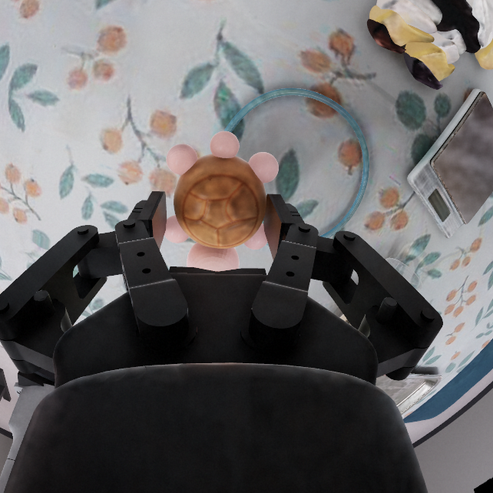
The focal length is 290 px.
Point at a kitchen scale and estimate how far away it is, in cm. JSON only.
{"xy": [435, 180], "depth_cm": 20.7}
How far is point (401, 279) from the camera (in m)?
0.082
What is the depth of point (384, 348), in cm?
6.7
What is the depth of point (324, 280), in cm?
11.3
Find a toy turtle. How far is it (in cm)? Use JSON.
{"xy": [211, 220], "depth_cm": 14.0}
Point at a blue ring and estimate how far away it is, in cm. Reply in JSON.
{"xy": [302, 93], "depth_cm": 18.8}
